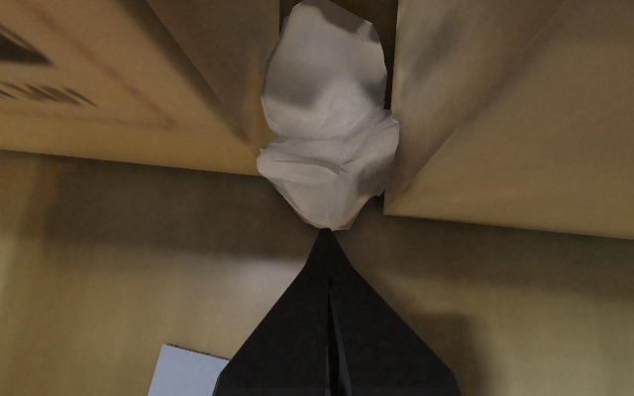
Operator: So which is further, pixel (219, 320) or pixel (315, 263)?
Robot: Pixel (219, 320) is further away.
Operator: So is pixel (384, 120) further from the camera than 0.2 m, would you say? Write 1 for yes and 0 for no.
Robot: 0
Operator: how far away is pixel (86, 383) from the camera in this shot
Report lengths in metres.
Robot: It's about 0.140 m away.
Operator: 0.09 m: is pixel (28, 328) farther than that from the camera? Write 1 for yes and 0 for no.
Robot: 1
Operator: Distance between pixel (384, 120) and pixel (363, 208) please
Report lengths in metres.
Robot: About 0.049 m, straight-line.
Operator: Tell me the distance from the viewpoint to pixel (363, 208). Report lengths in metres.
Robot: Depth: 0.149 m.
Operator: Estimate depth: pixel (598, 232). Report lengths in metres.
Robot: The camera is 0.129 m from pixel (598, 232).
